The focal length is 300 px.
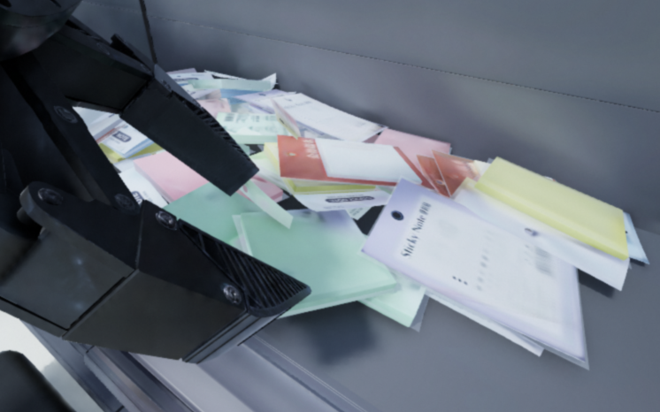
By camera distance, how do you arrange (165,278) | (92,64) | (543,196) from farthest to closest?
1. (543,196)
2. (92,64)
3. (165,278)

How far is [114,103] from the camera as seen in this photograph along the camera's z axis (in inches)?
5.28

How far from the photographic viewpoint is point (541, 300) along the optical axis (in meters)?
0.18

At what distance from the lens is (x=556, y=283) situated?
7.51 inches

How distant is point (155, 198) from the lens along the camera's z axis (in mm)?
220

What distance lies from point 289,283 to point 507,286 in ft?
0.47

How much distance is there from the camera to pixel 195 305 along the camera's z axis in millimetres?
65

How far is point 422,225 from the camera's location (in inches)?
8.20

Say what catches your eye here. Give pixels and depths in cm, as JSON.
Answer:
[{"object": "red white note pack", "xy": [385, 168], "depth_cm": 26.0}, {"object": "purple note pack", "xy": [426, 259], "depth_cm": 18.7}, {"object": "yellow note pack", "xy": [521, 203], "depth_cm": 23.2}]

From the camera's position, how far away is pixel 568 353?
0.16 meters

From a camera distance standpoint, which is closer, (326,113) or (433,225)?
(433,225)

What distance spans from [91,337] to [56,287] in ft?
0.05

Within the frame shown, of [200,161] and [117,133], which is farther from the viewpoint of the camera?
[117,133]

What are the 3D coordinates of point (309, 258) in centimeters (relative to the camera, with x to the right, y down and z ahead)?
(-1.3, 3.2, 17.2)

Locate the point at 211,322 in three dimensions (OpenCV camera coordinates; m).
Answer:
(-0.031, 0.030, 0.071)

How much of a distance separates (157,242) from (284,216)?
0.405ft

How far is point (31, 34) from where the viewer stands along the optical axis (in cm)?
6.3

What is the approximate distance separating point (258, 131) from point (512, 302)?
9.76 inches
